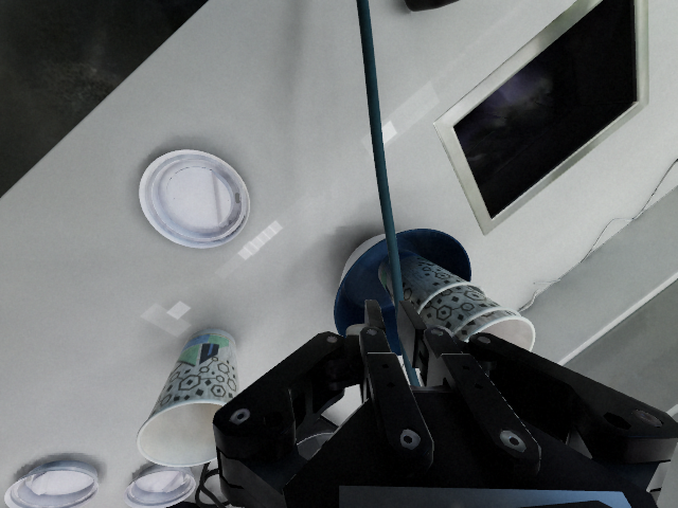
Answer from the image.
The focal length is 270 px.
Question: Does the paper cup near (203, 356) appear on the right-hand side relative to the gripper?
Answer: no

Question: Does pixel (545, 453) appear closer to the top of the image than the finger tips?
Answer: No.

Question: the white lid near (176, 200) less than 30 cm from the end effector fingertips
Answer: yes

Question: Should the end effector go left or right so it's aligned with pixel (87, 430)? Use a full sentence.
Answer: Compared with the jaws, pixel (87, 430) is off to the left.

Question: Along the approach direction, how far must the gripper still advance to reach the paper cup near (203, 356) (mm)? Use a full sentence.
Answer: Depth-wise, along the approach, the paper cup near (203, 356) lies in front of the fingers by 97 mm.

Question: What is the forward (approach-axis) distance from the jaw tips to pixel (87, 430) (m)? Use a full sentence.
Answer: The forward offset of pixel (87, 430) from the gripper's fingertips along the tool axis is 0.128 m.

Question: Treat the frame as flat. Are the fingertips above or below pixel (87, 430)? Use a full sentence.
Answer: The fingertips appear above pixel (87, 430) in the frame.

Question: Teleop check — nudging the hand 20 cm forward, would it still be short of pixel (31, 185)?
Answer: no

